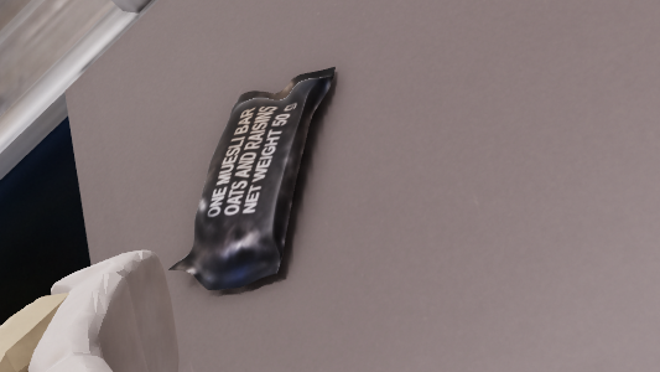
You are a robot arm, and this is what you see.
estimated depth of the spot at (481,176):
25 centimeters
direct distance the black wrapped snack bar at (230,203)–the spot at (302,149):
4 centimeters
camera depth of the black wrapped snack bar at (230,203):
31 centimeters
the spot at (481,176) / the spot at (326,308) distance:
8 centimeters
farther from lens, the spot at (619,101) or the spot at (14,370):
the spot at (619,101)
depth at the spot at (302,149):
31 centimeters
